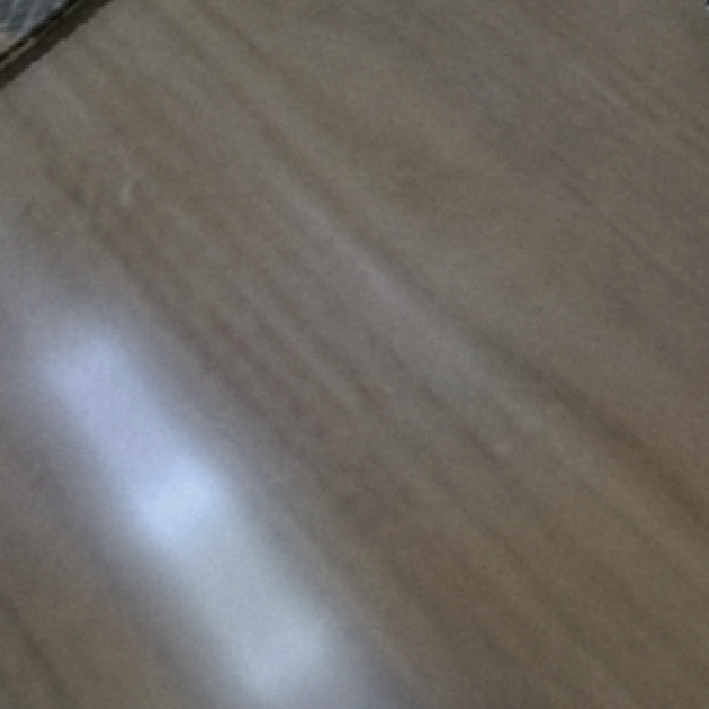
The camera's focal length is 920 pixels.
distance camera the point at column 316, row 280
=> It's roughly 17.8 cm from the lens.
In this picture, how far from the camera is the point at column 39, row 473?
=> I'd say 17.3 cm.
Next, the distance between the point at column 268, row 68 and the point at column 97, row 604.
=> That's roughly 11.7 cm.
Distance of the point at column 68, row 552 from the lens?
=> Approximately 16.4 cm.
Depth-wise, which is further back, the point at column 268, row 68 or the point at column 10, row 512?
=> The point at column 268, row 68, by depth.
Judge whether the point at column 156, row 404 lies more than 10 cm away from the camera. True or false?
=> True
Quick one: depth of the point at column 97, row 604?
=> Looks like 15.8 cm.
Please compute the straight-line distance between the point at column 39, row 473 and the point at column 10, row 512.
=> They're about 0.8 cm apart.
